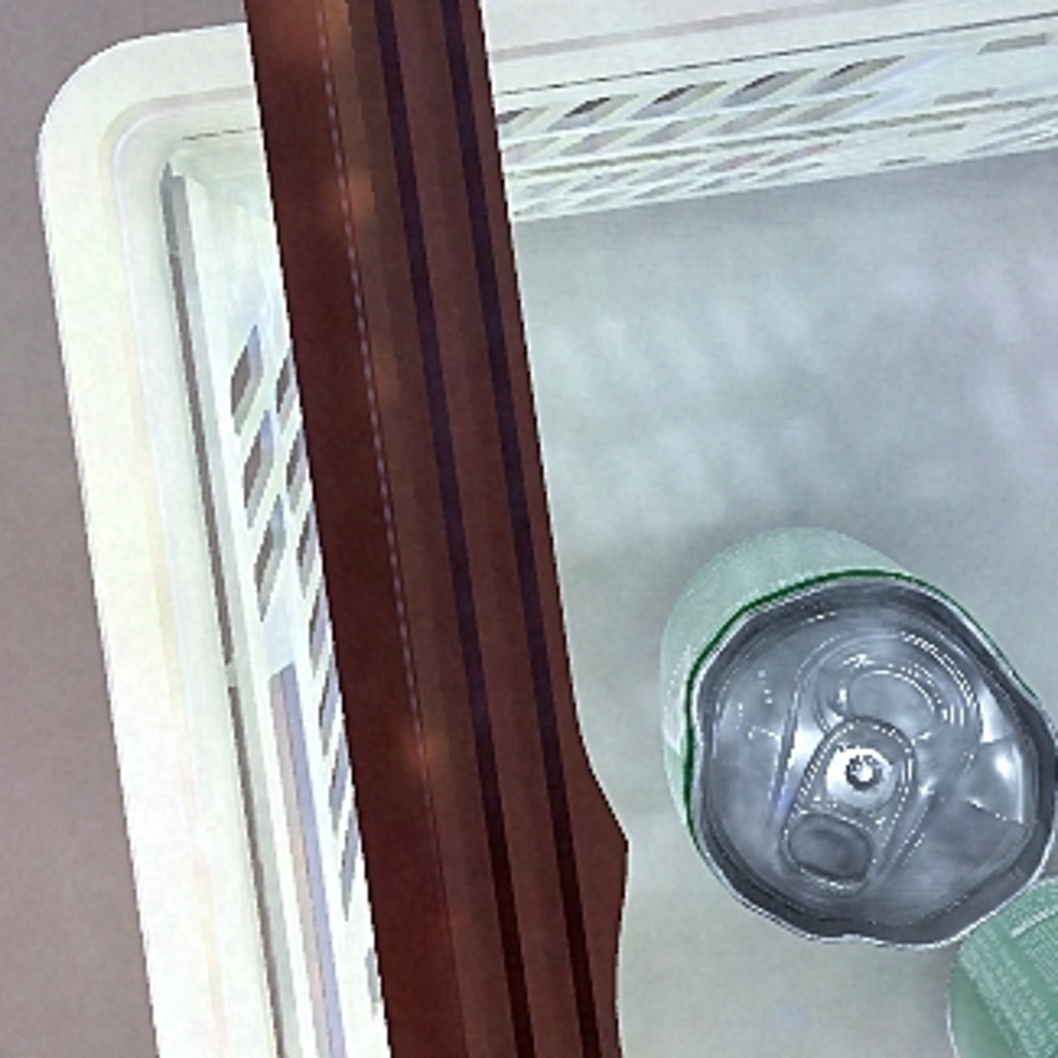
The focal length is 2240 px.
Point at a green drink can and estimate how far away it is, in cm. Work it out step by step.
Pixel: (844, 753)
Edge pixels: (700, 855), (989, 635)
Size in pixels = √((989 - 700)² + (855 - 635)²) = 363 px
Real size ≈ 4.8 cm
Depth = focal length · real size / size in pixels = 2240 · 4.8 / 363 = 29.6 cm
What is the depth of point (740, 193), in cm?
42.9
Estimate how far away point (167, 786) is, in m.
0.244
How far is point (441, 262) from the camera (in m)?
0.141
